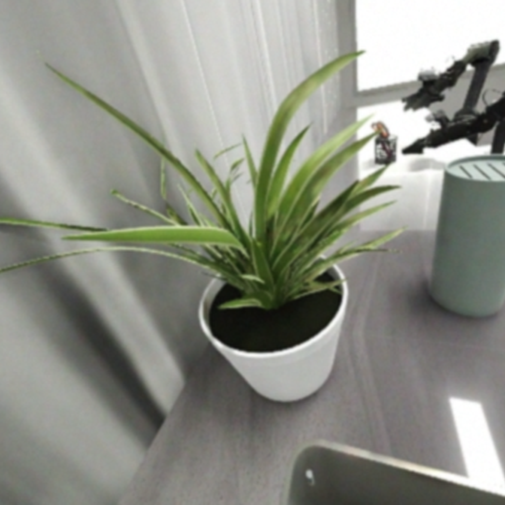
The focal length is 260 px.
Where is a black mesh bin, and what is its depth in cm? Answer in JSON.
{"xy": [383, 162], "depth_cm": 104.8}
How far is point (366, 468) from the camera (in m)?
0.282
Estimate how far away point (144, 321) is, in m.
0.332
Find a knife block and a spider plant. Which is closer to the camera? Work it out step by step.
Knife block: pixel (469, 226), depth ~ 33.1 cm
Spider plant: pixel (281, 336), depth ~ 29.0 cm
Compare the depths: 29.0 < 33.1
Closer to the camera: spider plant
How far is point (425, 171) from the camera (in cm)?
90.1
